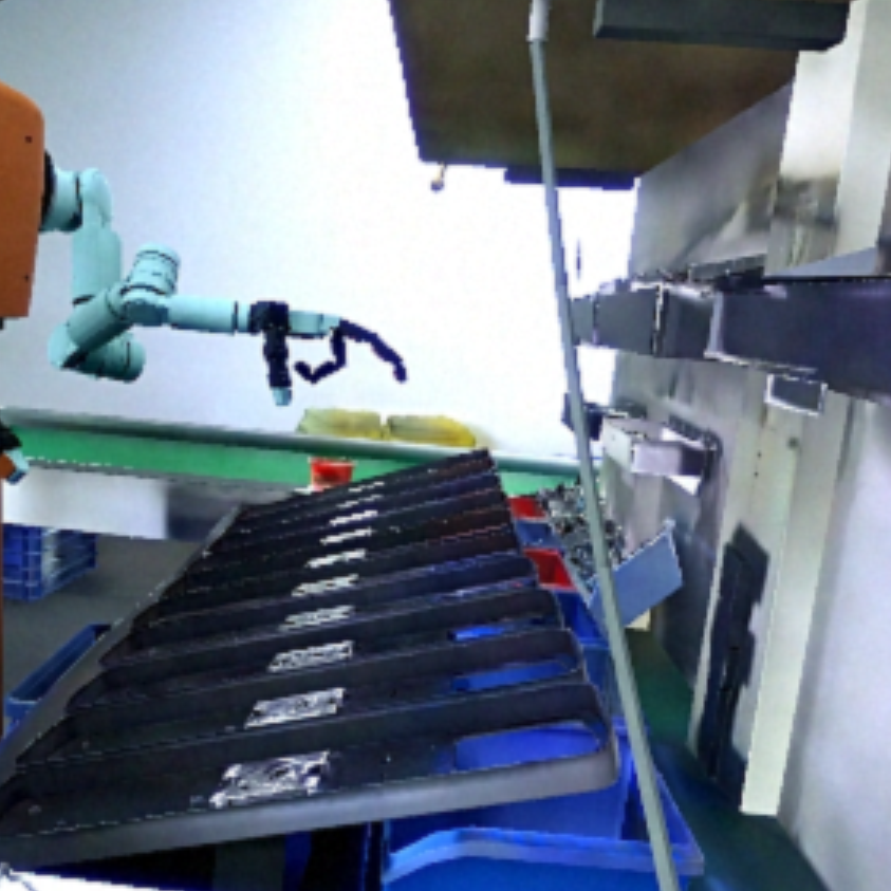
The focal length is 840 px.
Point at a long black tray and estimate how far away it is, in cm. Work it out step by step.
Pixel: (553, 645)
Edges: (28, 742), (582, 652)
Span in pixels = sqrt((582 - 28)^2 + (742 - 652)^2) = 561 px
True span: about 35.5 cm
Depth = focal length * true span / span in pixels = 840 * 35.5 / 561 = 53.2 cm
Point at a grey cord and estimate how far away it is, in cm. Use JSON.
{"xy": [610, 607], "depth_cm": 31.3}
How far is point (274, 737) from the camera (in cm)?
46.3
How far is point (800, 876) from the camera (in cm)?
50.4
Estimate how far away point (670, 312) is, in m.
0.62
